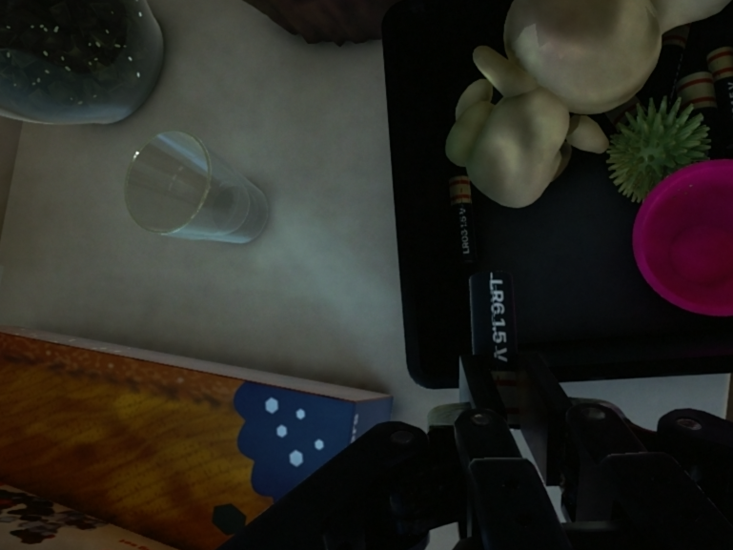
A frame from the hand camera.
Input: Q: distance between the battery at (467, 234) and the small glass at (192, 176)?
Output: 155 millimeters
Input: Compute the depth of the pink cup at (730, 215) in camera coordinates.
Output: 222 millimeters
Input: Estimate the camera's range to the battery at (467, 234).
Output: 260 millimeters
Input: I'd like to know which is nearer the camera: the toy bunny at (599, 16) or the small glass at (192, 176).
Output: the toy bunny
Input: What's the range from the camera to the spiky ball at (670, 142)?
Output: 212 millimeters
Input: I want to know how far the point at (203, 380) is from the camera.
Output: 260 millimeters
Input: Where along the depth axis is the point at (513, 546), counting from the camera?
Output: 76 millimeters
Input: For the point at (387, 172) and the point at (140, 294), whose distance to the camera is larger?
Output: the point at (140, 294)
